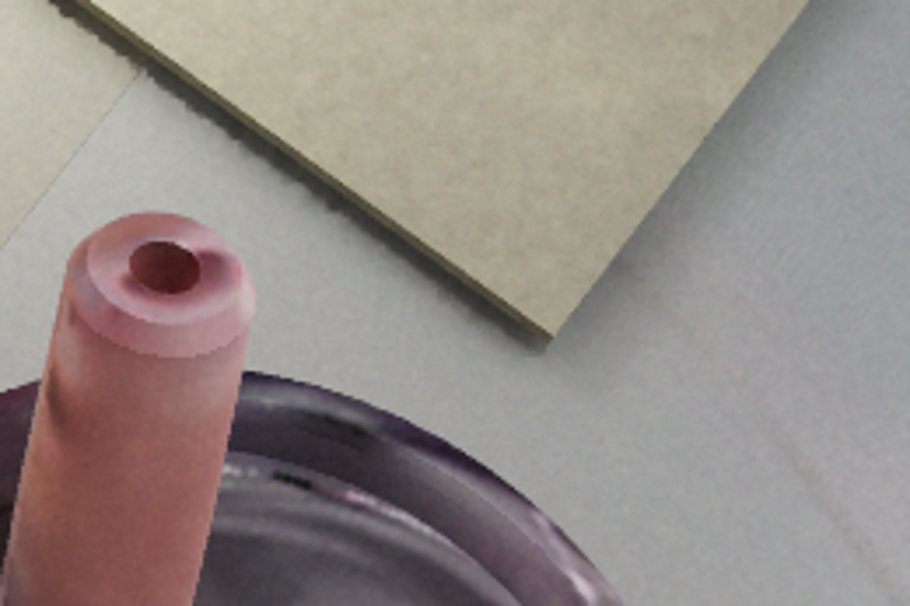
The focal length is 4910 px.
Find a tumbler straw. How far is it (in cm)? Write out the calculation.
Location: (131, 593)
Opposite edges: (21, 477), (212, 516)
Size in pixels = √((212 - 21)² + (516 - 477)²) = 195 px
True size ≈ 1.6 cm
Distance = focal length × true size / size in pixels = 4910 × 1.6 / 195 = 40.3 cm
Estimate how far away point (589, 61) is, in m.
0.70
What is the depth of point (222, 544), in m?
0.45
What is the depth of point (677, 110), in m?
0.70
